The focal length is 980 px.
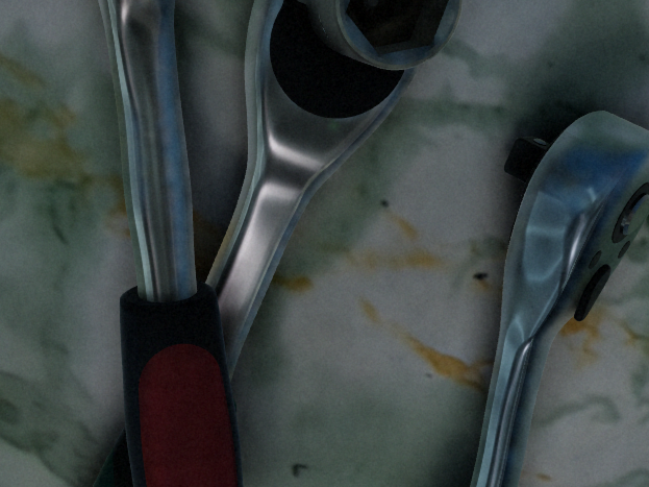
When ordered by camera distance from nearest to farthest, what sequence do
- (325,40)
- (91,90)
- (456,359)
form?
(325,40)
(91,90)
(456,359)

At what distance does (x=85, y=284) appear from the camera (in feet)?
0.58

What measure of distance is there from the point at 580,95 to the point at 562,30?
1.2cm

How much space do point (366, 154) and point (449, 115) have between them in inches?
0.63

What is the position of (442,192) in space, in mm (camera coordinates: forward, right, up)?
(180, 21, 9)

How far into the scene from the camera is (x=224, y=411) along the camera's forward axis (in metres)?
0.16

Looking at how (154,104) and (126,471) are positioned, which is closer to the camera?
(154,104)

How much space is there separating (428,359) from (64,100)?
84mm

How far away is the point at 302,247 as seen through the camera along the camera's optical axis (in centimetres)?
18.0

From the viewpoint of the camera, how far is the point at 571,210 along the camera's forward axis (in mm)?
157

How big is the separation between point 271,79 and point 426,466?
0.09m

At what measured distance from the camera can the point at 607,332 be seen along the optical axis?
0.19 m

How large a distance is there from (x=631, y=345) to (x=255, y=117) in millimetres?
92

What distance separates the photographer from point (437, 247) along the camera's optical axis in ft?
0.60

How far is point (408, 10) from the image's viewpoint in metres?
0.14

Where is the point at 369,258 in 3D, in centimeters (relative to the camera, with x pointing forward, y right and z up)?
(18.3, 0.8, -0.3)

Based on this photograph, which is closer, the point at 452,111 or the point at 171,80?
the point at 171,80

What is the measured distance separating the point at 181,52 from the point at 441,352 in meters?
0.08

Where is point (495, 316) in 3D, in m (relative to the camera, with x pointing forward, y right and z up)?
(0.190, 0.033, -0.014)

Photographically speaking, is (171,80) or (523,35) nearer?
(171,80)

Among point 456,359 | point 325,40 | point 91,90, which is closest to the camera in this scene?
point 325,40

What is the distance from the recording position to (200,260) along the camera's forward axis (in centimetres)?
17.9

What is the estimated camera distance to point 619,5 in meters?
0.17
